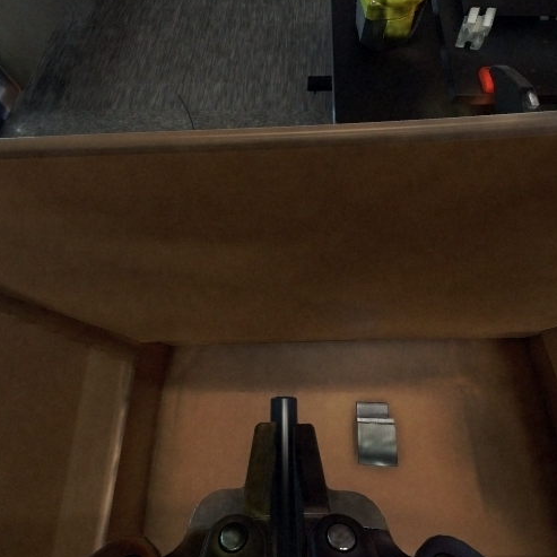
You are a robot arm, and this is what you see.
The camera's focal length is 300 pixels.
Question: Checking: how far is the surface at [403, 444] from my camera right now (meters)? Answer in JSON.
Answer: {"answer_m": 0.257}

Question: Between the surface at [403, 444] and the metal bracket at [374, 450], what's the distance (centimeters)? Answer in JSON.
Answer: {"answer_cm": 3.1}

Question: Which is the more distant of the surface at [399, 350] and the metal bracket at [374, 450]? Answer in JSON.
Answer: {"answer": "surface at [399, 350]"}

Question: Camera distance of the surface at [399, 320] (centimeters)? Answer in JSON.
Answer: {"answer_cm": 18.3}

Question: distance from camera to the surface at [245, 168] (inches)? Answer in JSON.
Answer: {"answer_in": 2.7}

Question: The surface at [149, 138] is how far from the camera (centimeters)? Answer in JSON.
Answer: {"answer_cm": 6.3}

